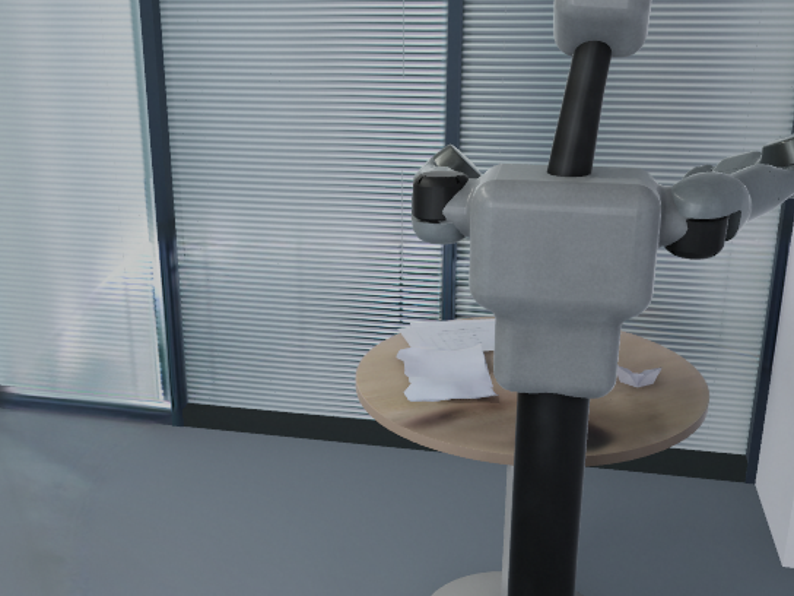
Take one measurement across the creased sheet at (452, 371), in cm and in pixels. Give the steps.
Actual size: about 19.6 cm
Edges: (406, 374), (485, 369)
Size in pixels = sqrt((485 - 406)^2 + (374 - 369)^2) = 79 px
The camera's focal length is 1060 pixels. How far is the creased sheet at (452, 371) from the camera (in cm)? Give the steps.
Distance = focal length * actual size / size in pixels = 1060 * 19.6 / 79 = 263.0 cm
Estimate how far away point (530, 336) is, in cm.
182.1
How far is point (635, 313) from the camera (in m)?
1.749
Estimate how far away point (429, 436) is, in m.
2.283
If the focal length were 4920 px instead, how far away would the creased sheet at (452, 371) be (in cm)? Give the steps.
Distance = focal length * actual size / size in pixels = 4920 * 19.6 / 79 = 1220.7 cm
